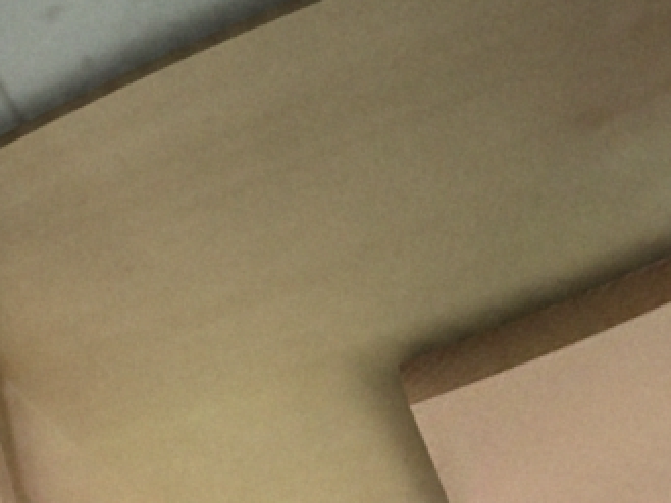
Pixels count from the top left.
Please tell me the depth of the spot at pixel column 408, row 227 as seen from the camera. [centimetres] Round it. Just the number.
19
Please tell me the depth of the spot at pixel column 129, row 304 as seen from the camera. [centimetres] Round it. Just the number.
19
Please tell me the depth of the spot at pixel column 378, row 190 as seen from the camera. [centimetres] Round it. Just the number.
18
